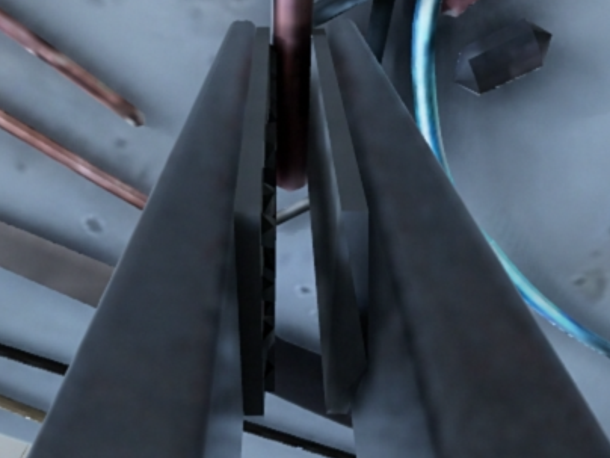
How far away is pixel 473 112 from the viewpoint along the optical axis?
0.133m

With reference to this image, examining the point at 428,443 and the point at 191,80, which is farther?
the point at 191,80

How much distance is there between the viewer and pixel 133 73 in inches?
4.83

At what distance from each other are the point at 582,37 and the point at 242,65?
0.303ft

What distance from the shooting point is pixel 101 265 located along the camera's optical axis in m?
0.150

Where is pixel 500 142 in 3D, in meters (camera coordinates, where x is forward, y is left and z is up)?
(0.138, -0.047, 0.021)

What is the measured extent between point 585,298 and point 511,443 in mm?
162

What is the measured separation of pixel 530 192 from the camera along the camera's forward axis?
0.147 meters

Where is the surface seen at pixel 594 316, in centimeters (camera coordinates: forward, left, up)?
(17.4, -8.5, -2.5)

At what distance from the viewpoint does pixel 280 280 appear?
16.2cm

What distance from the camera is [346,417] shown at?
6.92 inches

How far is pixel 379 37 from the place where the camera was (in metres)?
0.116

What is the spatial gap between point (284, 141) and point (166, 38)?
5.1 cm

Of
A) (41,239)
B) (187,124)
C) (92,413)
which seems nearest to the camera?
(92,413)

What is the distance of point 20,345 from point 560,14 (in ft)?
0.585

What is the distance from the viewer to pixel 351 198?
0.043m

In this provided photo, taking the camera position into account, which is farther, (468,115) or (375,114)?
(468,115)
